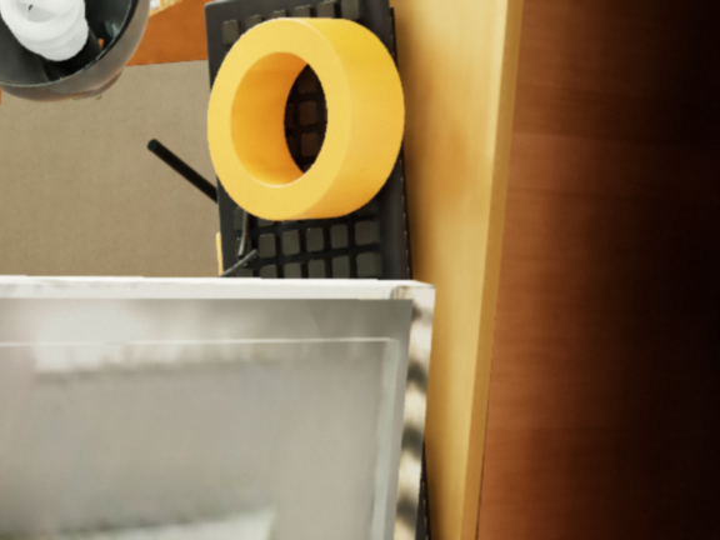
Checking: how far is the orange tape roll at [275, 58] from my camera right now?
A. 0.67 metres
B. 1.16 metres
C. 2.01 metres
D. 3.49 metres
C. 2.01 metres
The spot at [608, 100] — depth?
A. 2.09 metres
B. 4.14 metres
A. 2.09 metres
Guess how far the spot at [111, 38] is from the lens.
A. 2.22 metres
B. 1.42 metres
A. 2.22 metres
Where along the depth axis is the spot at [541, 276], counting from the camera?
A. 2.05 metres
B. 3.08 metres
A. 2.05 metres
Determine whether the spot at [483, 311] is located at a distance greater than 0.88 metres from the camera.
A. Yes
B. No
A. Yes
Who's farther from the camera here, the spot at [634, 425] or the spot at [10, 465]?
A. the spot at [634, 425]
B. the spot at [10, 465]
A. the spot at [634, 425]
